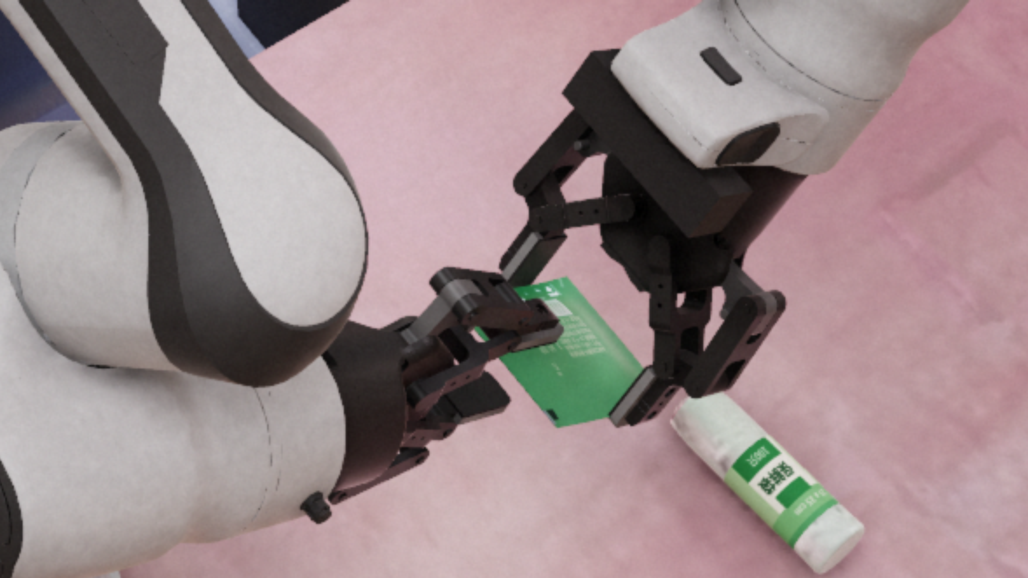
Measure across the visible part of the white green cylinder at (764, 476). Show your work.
True size ≈ 3.5 cm
Edge pixels: (742, 499), (788, 452)
Size in the image = √((788 - 742)² + (499 - 452)²) = 66 px
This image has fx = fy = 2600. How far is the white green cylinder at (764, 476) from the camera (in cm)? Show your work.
Depth = focal length · true size / size in the image = 2600 · 3.5 / 66 = 137.9 cm
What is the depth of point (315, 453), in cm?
106.9
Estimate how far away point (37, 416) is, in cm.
97.6
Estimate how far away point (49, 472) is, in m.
0.969
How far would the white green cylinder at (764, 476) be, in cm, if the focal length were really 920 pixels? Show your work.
Depth = focal length · true size / size in the image = 920 · 3.5 / 66 = 48.8 cm
